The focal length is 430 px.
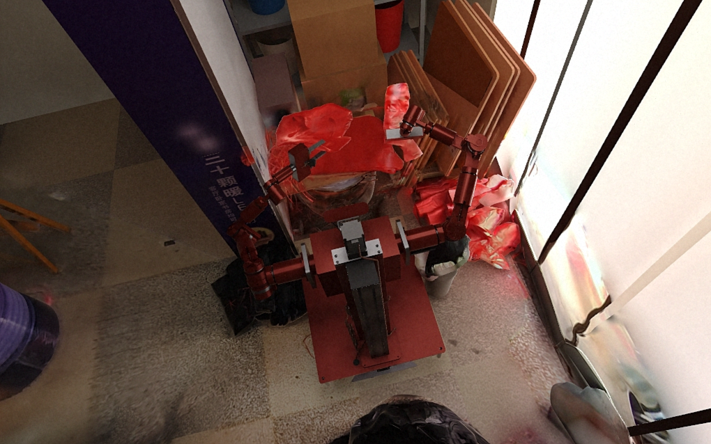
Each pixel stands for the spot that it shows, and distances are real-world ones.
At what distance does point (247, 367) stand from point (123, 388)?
0.64 metres

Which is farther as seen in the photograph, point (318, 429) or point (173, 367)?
point (173, 367)

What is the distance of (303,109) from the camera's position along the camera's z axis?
120.41 inches

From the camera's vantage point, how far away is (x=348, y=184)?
7.214 feet

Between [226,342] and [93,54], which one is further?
[226,342]

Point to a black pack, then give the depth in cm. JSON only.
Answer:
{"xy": [227, 282], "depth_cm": 236.4}

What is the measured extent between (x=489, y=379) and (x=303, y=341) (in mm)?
925

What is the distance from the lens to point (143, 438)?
2.06 meters

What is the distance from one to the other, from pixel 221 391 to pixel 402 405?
904 mm

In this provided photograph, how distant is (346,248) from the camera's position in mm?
1171

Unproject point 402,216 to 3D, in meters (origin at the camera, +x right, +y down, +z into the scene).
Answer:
(0.276, -0.035, 2.531)

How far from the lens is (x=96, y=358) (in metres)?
2.28

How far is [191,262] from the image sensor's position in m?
2.52

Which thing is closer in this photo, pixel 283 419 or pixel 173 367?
pixel 283 419

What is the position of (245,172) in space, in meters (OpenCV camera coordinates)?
(-0.454, -0.205, 1.778)

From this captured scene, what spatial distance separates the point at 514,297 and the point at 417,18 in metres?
2.28

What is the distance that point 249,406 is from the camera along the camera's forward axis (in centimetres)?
208.3

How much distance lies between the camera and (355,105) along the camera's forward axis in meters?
2.47
